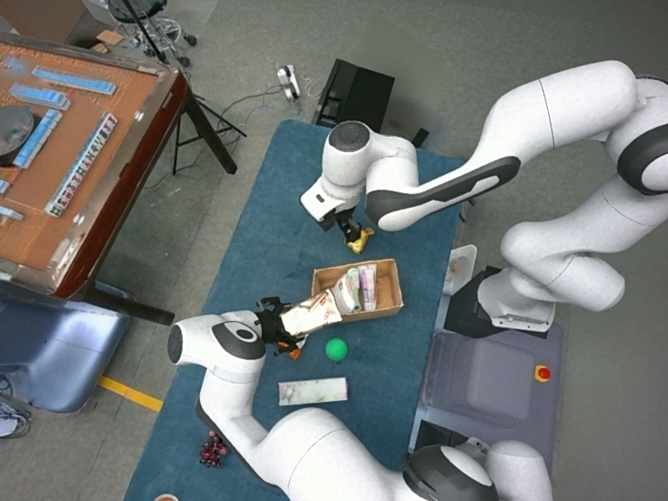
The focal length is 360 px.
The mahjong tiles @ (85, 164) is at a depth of 1.34 m.
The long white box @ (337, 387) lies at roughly 1.02 m from the camera.
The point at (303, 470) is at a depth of 0.43 m.
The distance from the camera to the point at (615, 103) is 0.49 m.
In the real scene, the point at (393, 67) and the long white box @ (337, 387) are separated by 2.14 m, point to point.
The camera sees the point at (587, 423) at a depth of 1.65 m.
